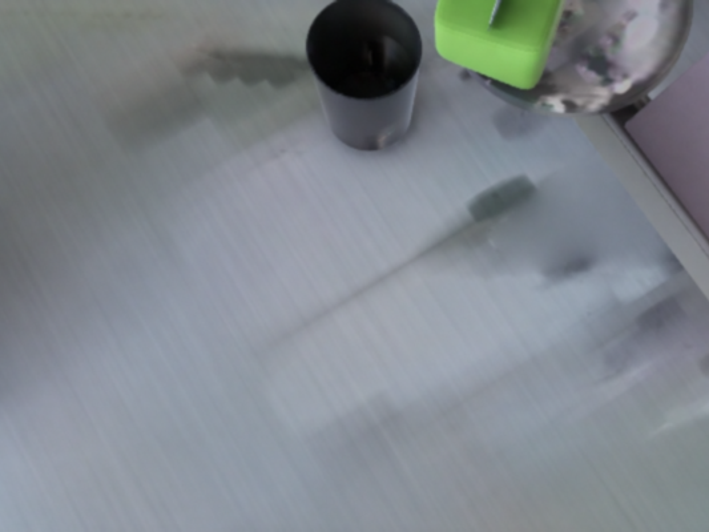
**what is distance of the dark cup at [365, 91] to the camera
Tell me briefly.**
90.6 cm.

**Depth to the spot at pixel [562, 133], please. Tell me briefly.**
Its depth is about 89.5 cm.

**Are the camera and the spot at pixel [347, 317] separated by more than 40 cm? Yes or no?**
Yes.

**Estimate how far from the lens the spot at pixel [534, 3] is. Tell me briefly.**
I'd estimate 68.3 cm.

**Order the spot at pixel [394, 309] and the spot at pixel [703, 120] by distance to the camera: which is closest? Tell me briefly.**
The spot at pixel [703, 120] sits closer.

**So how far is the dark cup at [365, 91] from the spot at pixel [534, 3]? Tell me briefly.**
Looks like 24.8 cm.

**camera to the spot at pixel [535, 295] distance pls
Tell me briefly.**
Roughly 85.5 cm.

